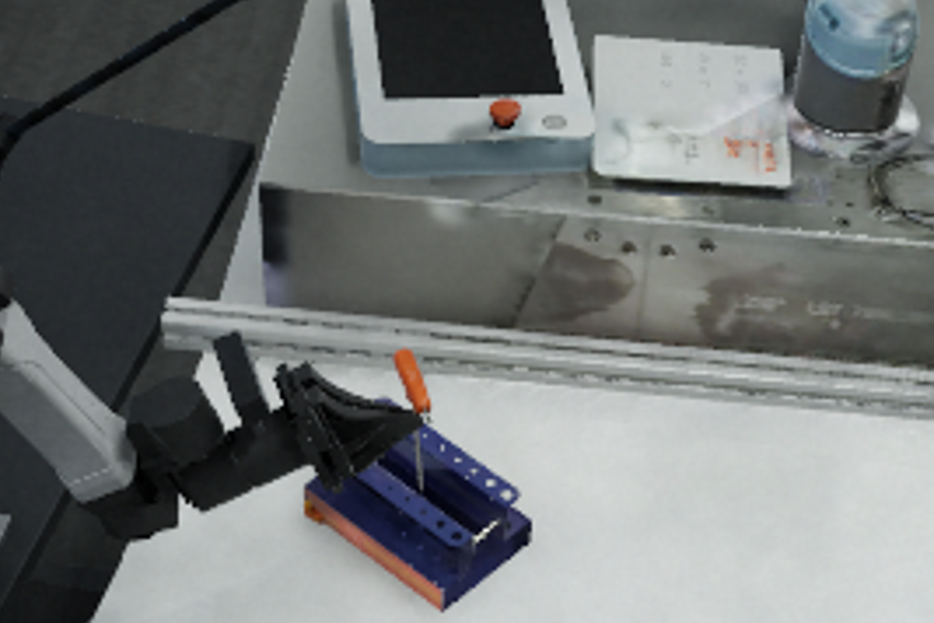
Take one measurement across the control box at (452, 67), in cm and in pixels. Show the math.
True size ≈ 23.5 cm
Edge pixels: (353, 71), (580, 63)
Size in pixels = √((580 − 353)² + (71 − 63)²) = 227 px
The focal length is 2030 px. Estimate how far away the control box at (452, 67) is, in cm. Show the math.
Distance = focal length × true size ÷ size in pixels = 2030 × 23.5 ÷ 227 = 210.2 cm
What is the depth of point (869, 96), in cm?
207.9
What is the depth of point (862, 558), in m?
1.991
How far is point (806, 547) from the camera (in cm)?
199.5
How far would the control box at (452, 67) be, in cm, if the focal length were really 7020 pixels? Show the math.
Distance = focal length × true size ÷ size in pixels = 7020 × 23.5 ÷ 227 = 726.7 cm
